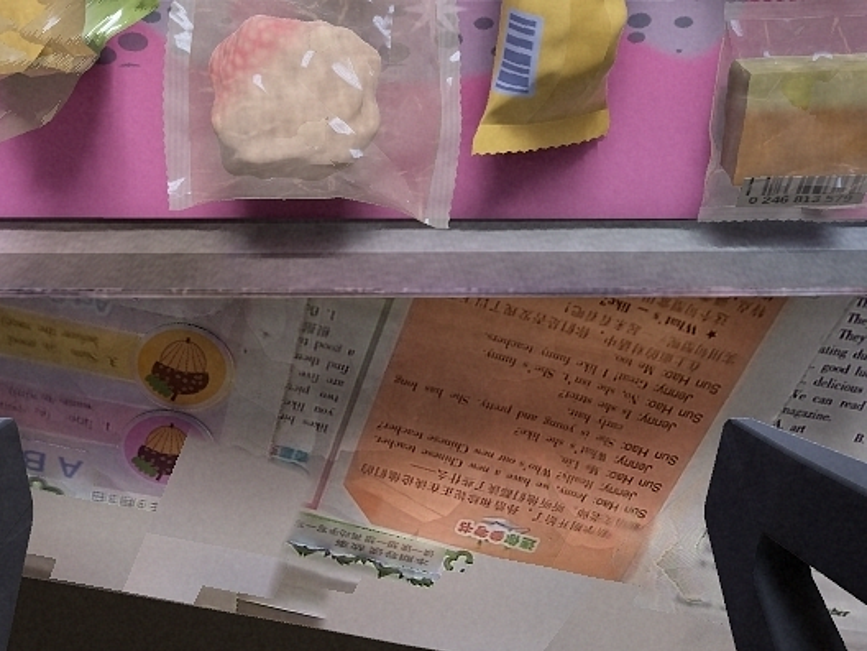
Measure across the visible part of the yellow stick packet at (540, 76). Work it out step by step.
True size ≈ 2.7 cm
Edges: (493, 69), (607, 88)
Size in pixels = sqrt((607 - 493)^2 + (88 - 69)^2) = 116 px
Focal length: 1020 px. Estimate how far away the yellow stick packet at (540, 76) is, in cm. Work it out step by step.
Distance = focal length * true size / size in pixels = 1020 * 2.7 / 116 = 23.7 cm
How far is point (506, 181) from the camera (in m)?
0.257
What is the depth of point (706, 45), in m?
0.239
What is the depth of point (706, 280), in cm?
23.9
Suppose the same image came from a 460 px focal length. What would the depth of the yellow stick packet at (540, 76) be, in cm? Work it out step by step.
Distance = focal length * true size / size in pixels = 460 * 2.7 / 116 = 10.7 cm
